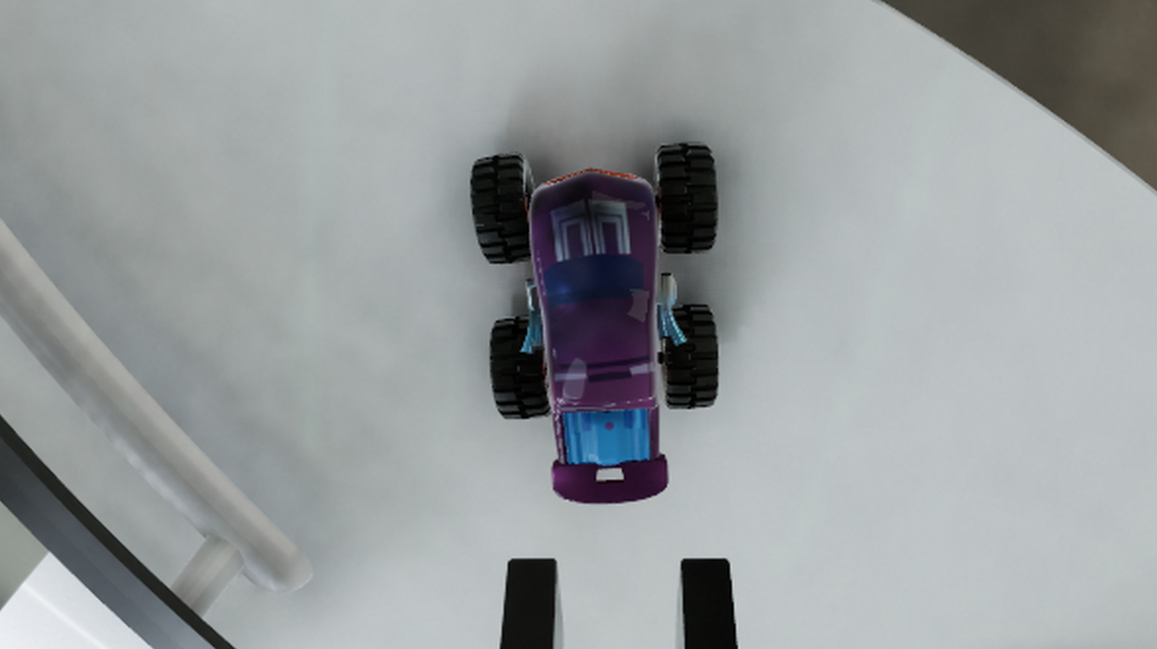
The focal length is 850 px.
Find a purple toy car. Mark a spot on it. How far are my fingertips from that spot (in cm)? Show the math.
Where the fingertips would meet: pixel (619, 594), depth ≈ 12.5 cm
Purple toy car: pixel (587, 390), depth ≈ 16.7 cm
Forward = object depth − fingertip depth = 16.7 − 12.5 = 4.2 cm
Right of the fingertips ≈ -0.6 cm
Down from the fingertips ≈ -3.0 cm
Straight-line distance = √(forward² + right² + down²) = √(4.2² + (-0.6)² + (-3.0)²) = 5.2 cm
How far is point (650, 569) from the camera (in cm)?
25.0
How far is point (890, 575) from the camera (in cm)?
25.4
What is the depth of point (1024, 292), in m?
0.212
